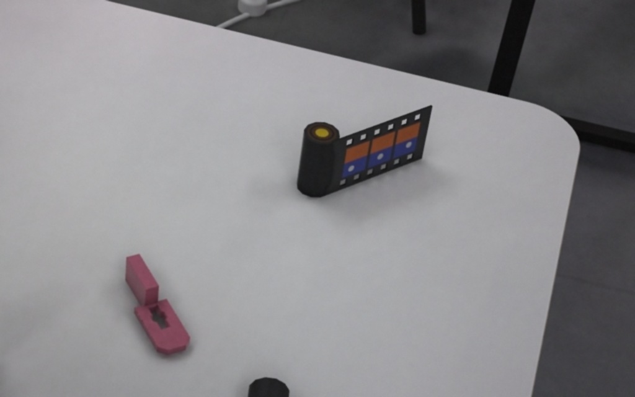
Operator: The spot at pixel [240, 259] and the film at [355, 158]: distance? Answer in millimeters. Answer in JSON.
Robot: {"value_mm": 115}
Operator: I need to know: is the spot at pixel [240, 259] over 1700mm from the camera? Answer in JSON.
Robot: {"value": false}
Operator: What distance separates the spot at pixel [173, 124] from the camera? Answer in millimeters. Answer in JSON.
Robot: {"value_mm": 1131}
